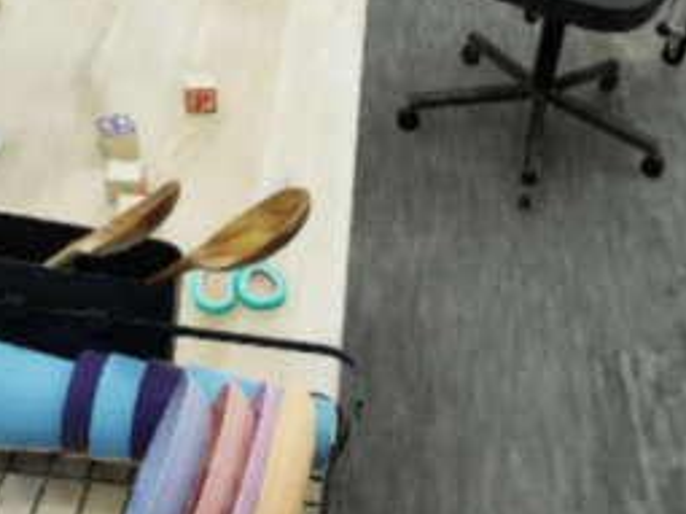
How far is the spot at pixel <119, 63> from where the picture was taken?
Answer: 1250 mm
Compare the depth of the blue plate at <189, 439> and the brown wooden spoon at <283, 216>. Which is farther?
Answer: the brown wooden spoon
Need depth of the spot at pixel <582, 106> from the camera.
Answer: 2647 mm
What's the z-distance of the spot at pixel <633, 1> from the camera?
Answer: 2284 mm
At what distance from the camera does the spot at pixel <326, 243> appear?
Answer: 1053 mm
which is nearer, the spot at pixel <213, 257> or the spot at pixel <213, 308>
Answer: the spot at pixel <213, 257>
how far between the brown wooden spoon at <283, 216> and the blue plate at <189, 439>
Answer: 173 mm
